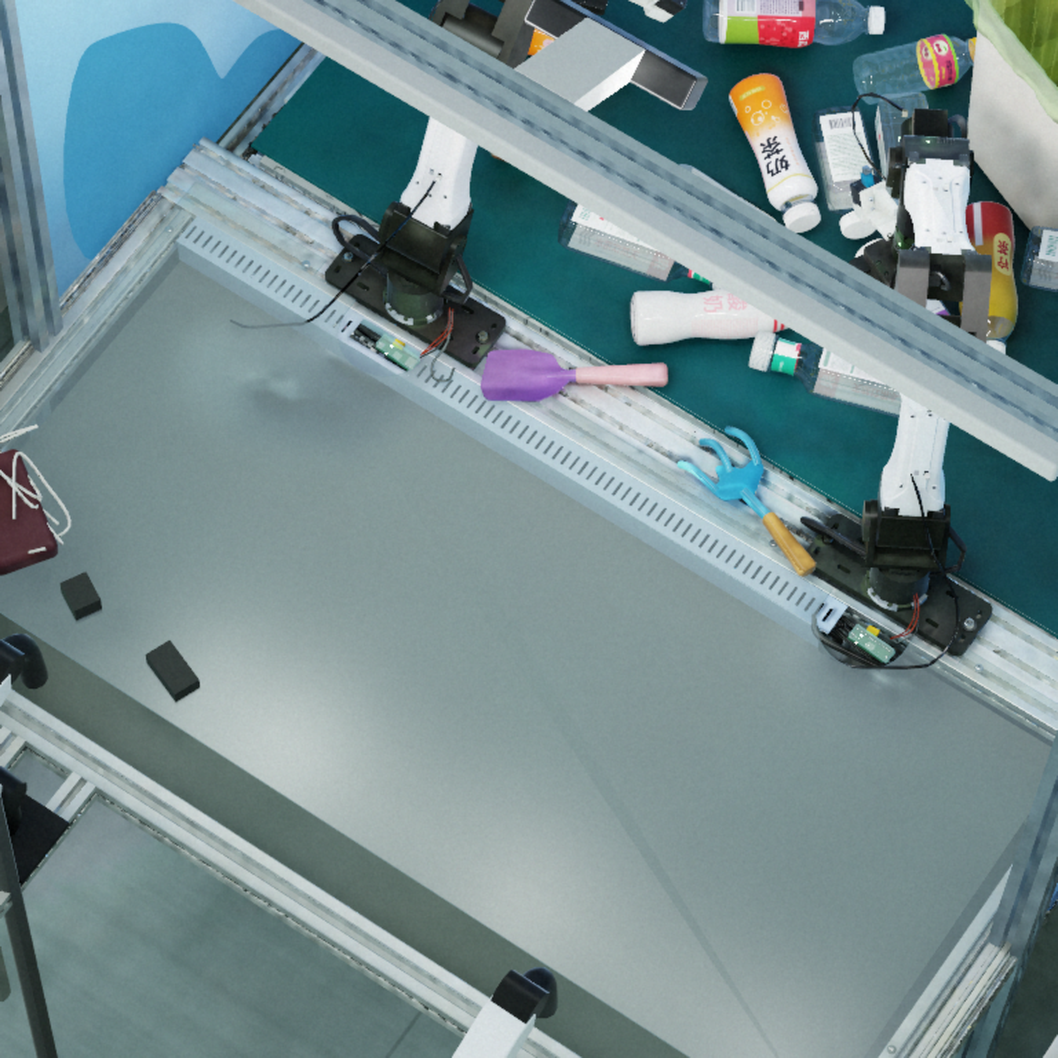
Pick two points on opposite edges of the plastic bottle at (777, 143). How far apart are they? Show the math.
Real span ~ 5.0 cm
Edges: (753, 152), (796, 136)
Span in pixels = sqrt((796 - 753)**2 + (152 - 136)**2) = 46 px
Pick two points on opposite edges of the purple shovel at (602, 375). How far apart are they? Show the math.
Real span ~ 20.0 cm
Edges: (482, 375), (668, 375)
Span in pixels = 668 - 482 = 186 px
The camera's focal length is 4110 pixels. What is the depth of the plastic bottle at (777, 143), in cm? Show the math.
Distance = focal length * real span / span in pixels = 4110 * 5.0 / 46 = 446.7 cm
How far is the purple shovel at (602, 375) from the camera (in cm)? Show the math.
Distance = focal length * real span / span in pixels = 4110 * 20.0 / 186 = 441.9 cm
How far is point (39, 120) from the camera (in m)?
4.19
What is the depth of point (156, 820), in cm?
419.7
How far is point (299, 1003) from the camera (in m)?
4.92
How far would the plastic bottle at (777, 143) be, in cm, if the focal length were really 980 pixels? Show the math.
Distance = focal length * real span / span in pixels = 980 * 5.0 / 46 = 106.5 cm
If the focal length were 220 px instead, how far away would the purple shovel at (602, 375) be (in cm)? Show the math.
Distance = focal length * real span / span in pixels = 220 * 20.0 / 186 = 23.7 cm
